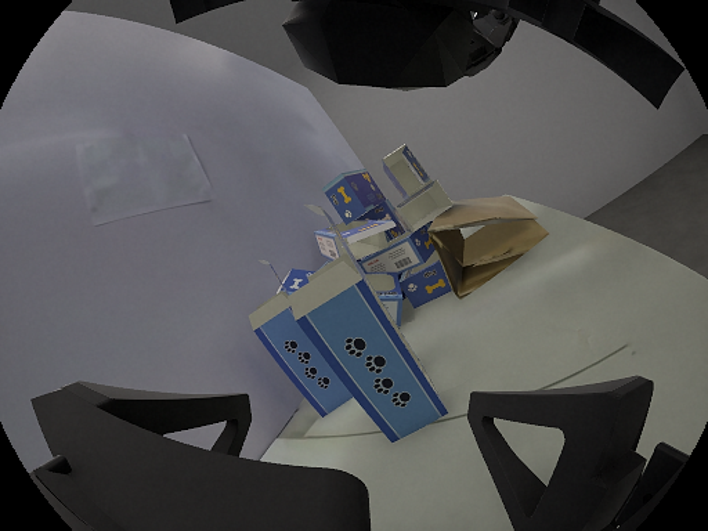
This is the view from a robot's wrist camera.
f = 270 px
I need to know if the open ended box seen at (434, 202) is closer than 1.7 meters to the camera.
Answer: yes
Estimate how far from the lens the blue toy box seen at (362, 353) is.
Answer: The distance between the camera and the blue toy box seen at (362, 353) comes out to 0.232 meters.
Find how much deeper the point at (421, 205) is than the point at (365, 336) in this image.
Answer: Subtracting the depth of the point at (365, 336) from that of the point at (421, 205) gives 0.505 meters.
